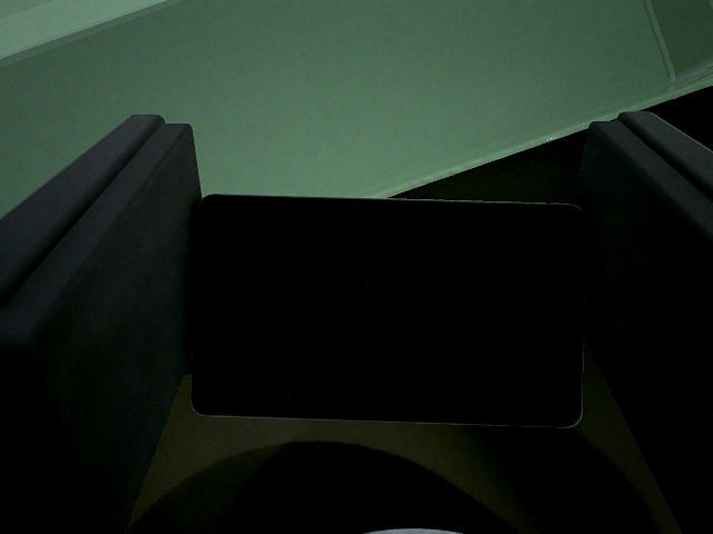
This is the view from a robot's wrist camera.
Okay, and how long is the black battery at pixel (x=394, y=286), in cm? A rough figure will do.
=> 4 cm
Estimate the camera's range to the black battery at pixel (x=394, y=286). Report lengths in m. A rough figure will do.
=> 0.07 m
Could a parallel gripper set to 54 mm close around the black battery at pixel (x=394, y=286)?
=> yep
